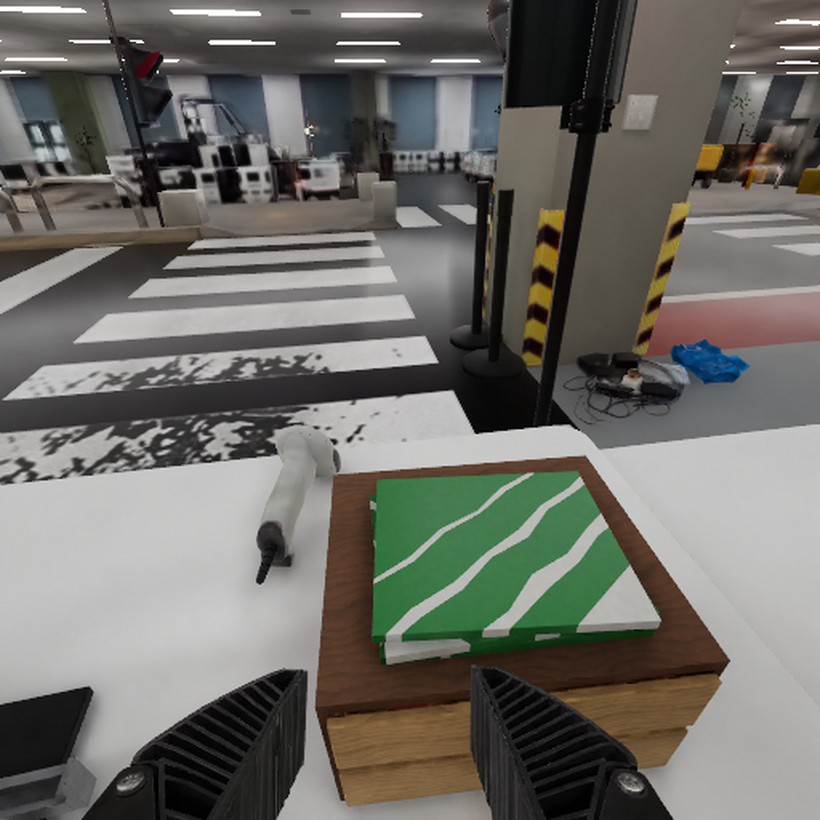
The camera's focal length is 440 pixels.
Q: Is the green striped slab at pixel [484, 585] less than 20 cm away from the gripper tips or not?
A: yes
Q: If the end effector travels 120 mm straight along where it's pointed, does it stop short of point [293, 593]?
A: yes
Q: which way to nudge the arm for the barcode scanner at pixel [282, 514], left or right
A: left
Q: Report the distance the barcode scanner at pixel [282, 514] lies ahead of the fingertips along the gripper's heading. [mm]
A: 285 mm
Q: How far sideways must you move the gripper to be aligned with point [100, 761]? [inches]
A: left 8.1 in
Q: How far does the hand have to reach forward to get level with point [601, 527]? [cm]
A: 14.4 cm
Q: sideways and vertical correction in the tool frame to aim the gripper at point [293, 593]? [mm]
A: left 101 mm, then down 61 mm
